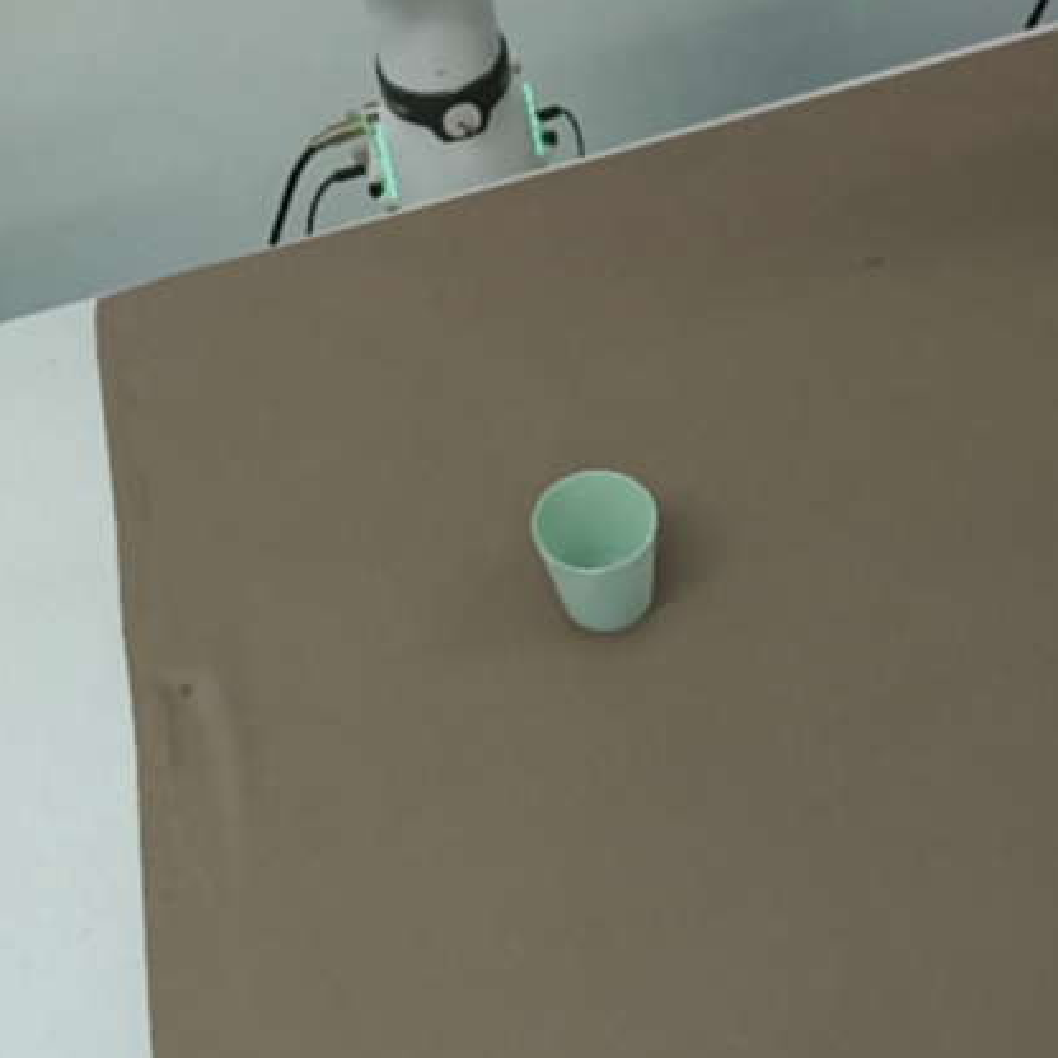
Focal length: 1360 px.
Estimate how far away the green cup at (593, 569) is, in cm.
88.4
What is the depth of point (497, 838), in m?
0.80
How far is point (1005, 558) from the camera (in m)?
0.86
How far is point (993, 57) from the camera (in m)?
1.17
